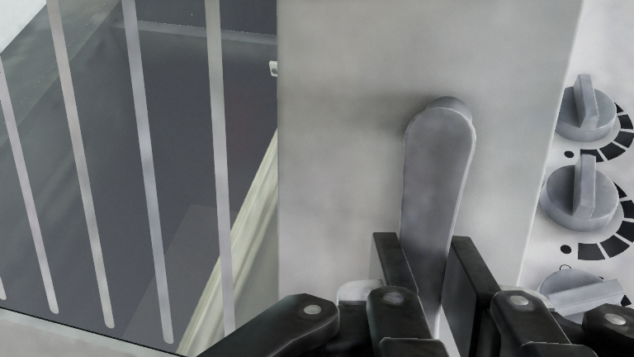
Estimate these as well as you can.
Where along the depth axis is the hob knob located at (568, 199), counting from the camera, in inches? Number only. 12.8
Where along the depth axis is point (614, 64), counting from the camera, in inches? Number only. 16.0
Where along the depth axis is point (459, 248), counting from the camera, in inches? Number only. 6.3
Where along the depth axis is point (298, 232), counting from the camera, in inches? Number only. 8.1
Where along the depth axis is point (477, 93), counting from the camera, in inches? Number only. 6.5
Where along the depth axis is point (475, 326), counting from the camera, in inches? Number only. 5.4
